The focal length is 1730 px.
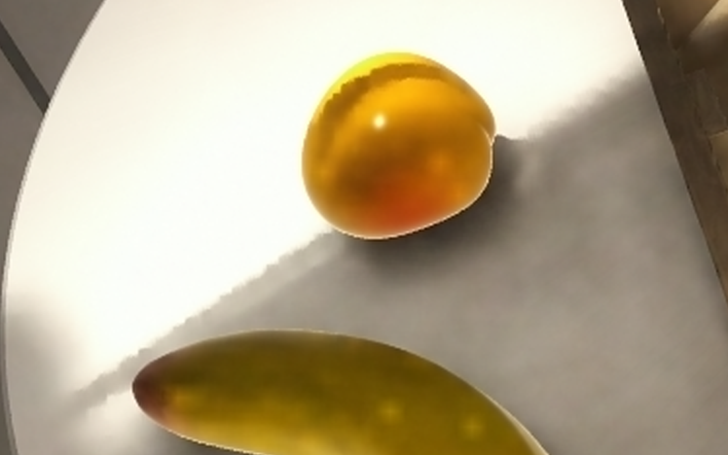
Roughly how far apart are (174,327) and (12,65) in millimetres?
769

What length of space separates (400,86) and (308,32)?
165mm

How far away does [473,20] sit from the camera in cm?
62.0

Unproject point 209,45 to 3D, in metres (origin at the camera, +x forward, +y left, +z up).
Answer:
(0.690, 0.062, 0.073)

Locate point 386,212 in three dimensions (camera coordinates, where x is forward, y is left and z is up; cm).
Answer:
(50.7, -0.7, 0.4)

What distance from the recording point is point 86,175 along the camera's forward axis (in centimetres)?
64.9

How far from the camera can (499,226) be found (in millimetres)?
519

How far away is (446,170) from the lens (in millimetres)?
504

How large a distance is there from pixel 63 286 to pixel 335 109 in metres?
0.138

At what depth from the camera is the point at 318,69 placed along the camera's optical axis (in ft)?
2.097

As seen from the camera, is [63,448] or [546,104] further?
[546,104]

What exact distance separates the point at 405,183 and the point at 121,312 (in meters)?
0.120

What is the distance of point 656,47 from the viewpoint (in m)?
0.460

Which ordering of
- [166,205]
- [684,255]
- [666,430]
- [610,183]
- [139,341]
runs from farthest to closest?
[166,205] > [139,341] > [610,183] > [684,255] > [666,430]

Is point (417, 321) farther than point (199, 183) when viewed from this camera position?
No

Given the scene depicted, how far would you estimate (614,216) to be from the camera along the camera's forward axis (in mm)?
500

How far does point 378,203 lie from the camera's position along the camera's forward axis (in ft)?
1.658
